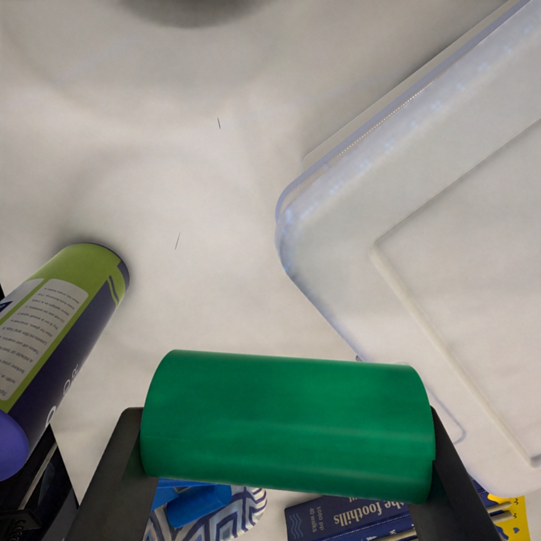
Need to know if the blue cylinder at (190, 504) is further from the camera than the green cylinder at (288, 424). Yes or no? Answer: Yes.
Estimate how far from the lens pixel (87, 404) is. [inches] Answer: 11.7 in.
Between pixel (420, 266) and pixel (278, 132), what's closest to the camera? Answer: Pixel (420, 266).
what depth is pixel (21, 63) at
[inches] Answer: 7.3 in.
What is the distance between the camera and pixel (388, 519) (inches)? Answer: 13.4 in.
which one is more distant pixel (516, 270) or pixel (53, 399) Answer: Pixel (53, 399).
Using depth, how far is the blue cylinder at (190, 504) from the green cylinder at (288, 424) (inches)? Answer: 13.2 in.
Let me check the distance from pixel (21, 63) to pixel (388, 519). [inches] Answer: 18.4 in.
